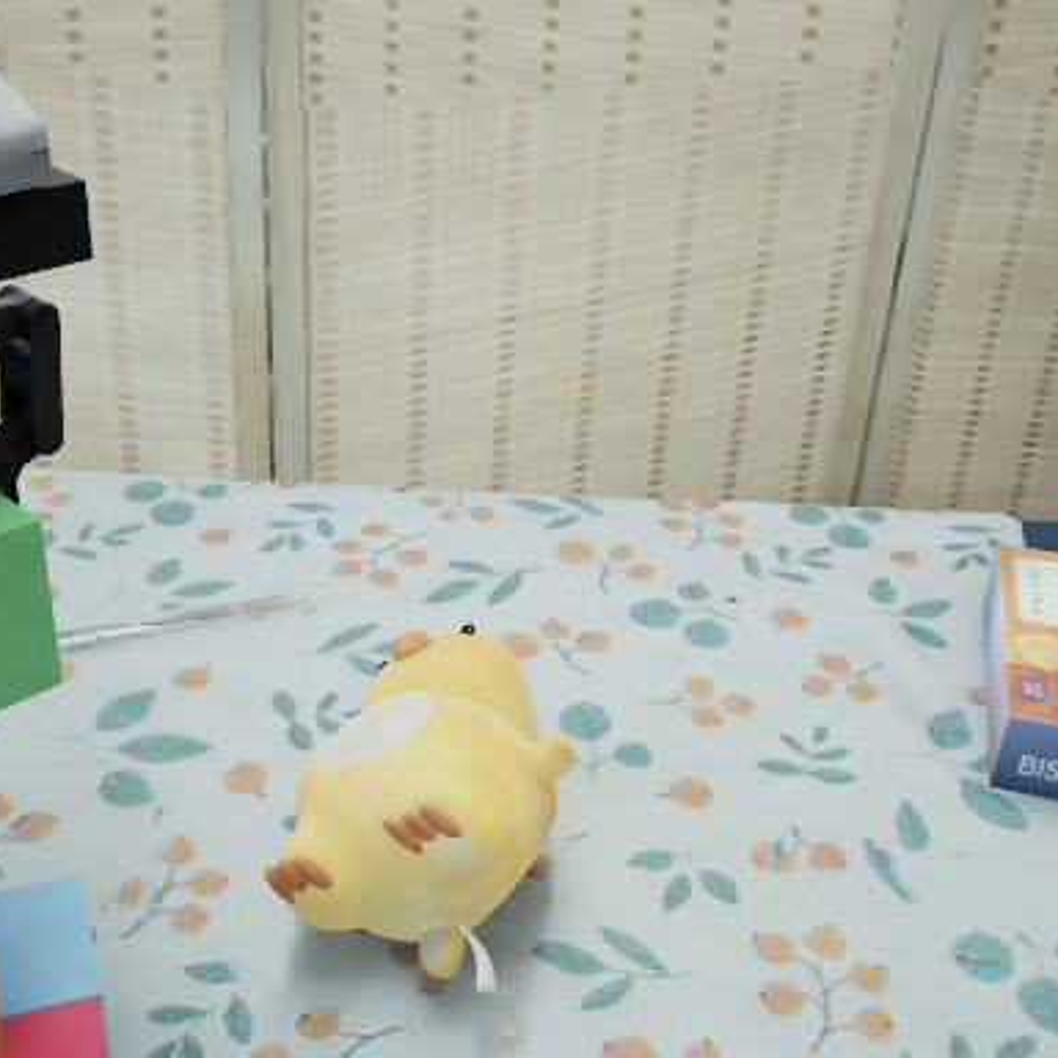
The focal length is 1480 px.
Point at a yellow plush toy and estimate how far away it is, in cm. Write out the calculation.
Location: (428, 783)
Edges: (319, 745), (545, 838)
Span in pixels = sqrt((545 - 319)^2 + (838 - 745)^2) = 244 px
True span: about 11.2 cm
Depth = focal length * true span / span in pixels = 1480 * 11.2 / 244 = 67.9 cm
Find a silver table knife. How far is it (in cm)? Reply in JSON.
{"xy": [73, 635], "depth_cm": 89.3}
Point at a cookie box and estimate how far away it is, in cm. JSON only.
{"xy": [1056, 745], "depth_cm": 80.9}
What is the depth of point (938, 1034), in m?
0.673
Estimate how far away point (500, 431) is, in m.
1.357
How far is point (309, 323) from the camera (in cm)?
136.2
